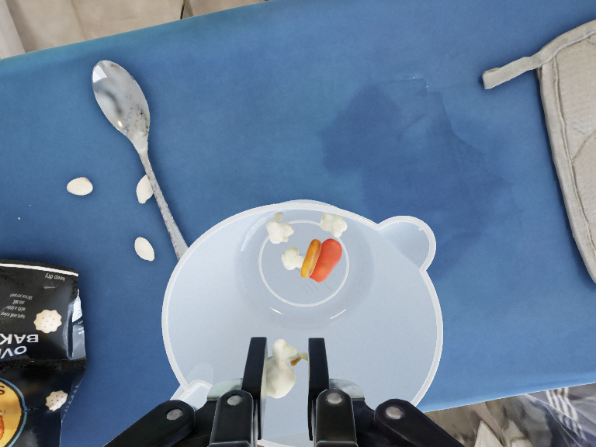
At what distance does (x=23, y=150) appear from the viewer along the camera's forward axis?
283mm

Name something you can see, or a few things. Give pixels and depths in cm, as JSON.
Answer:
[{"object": "red sweet", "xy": [326, 265], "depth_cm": 28.8}, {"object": "silver spoon", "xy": [134, 111], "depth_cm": 27.6}, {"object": "popcorn", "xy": [283, 382], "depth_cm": 15.7}, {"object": "orange sweet", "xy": [305, 267], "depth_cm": 27.9}]

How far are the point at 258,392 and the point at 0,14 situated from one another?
1368 millimetres

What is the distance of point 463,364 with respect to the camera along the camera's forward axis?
317 millimetres

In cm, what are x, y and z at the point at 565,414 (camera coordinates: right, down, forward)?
(48.7, 34.7, 68.7)

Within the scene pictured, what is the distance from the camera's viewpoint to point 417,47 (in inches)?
10.56

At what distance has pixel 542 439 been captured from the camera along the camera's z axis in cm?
78.6

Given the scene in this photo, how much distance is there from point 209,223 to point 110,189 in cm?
7.9

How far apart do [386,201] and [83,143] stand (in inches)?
9.12

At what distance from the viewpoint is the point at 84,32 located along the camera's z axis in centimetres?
108.7

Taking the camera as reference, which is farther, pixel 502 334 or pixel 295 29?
pixel 502 334

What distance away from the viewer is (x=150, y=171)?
0.907 ft

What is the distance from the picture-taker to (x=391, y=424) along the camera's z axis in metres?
0.11

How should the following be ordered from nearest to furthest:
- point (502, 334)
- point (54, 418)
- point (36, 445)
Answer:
point (36, 445) → point (54, 418) → point (502, 334)

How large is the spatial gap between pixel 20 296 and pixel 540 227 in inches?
15.79

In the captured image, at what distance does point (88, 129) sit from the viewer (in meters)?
0.28

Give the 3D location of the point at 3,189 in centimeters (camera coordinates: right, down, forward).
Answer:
(-22.5, -2.6, 28.9)

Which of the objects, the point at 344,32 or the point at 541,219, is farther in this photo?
the point at 541,219
